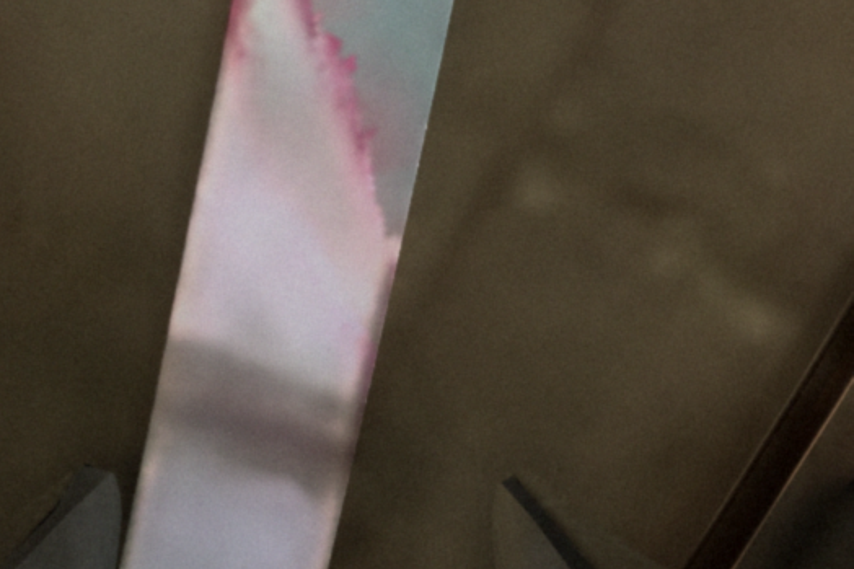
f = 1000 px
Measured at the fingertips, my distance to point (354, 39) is 0.06 meters.
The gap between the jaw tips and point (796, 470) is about 0.08 meters.
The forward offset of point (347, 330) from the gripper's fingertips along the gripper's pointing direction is 0.02 meters.
